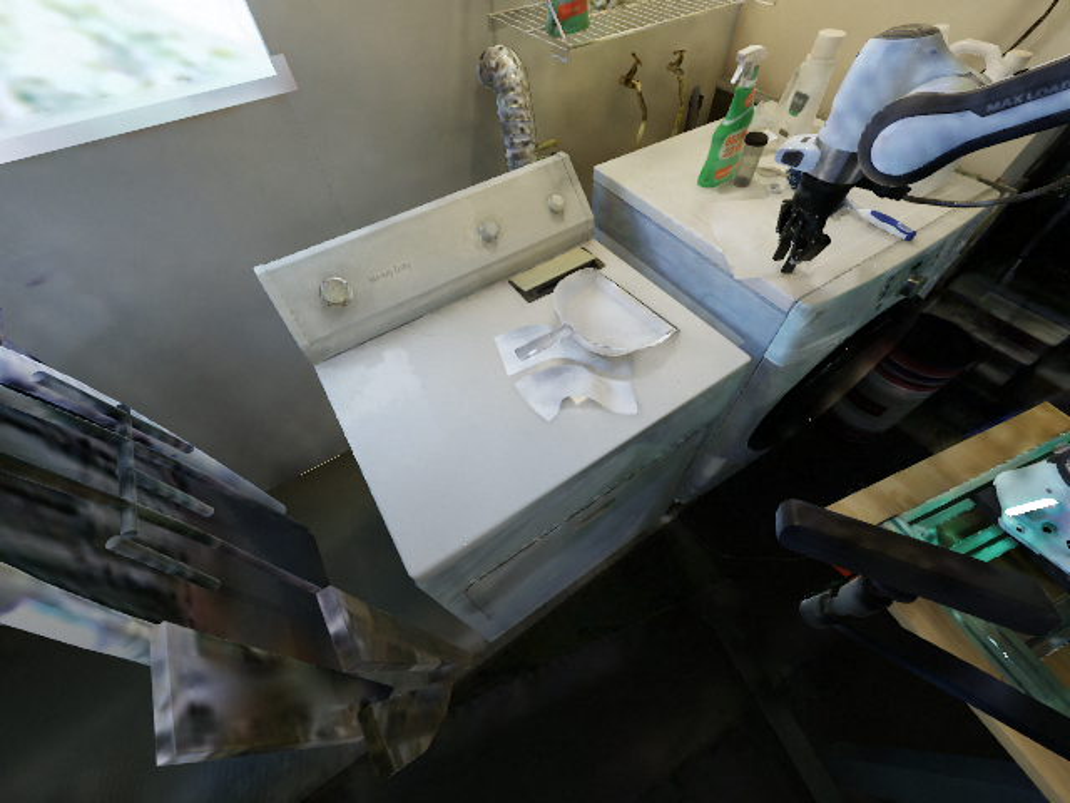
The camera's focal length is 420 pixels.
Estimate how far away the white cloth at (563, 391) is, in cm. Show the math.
Real size: about 21.4 cm
Endpoints: (520, 394), (631, 387)
Apparent size = sqrt((631 - 520)^2 + (394 - 387)^2) = 111 px
Distance = focal length * real size / apparent size = 420 * 21.4 / 111 = 81.0 cm
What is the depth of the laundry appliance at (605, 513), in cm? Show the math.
Real size: about 63.2 cm
Endpoints: (478, 605), (693, 451)
Apparent size = sqrt((693 - 478)^2 + (605 - 451)^2) = 264 px
Distance = focal length * real size / apparent size = 420 * 63.2 / 264 = 100.5 cm
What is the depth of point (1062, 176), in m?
1.087
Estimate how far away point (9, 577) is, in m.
0.432
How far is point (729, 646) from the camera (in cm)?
126.2
